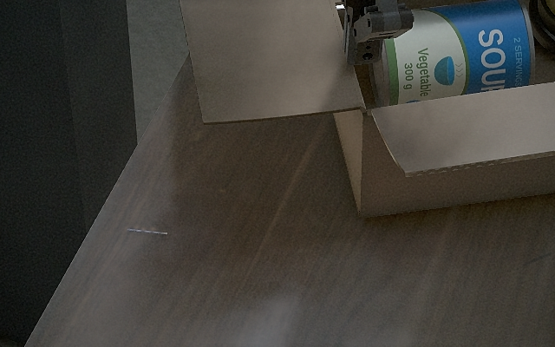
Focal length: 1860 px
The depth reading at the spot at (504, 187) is 4 ft.
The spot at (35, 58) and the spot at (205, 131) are 2 ft apart.
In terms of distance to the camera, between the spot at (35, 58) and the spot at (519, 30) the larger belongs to the spot at (35, 58).
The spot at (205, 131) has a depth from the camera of 4 ft.
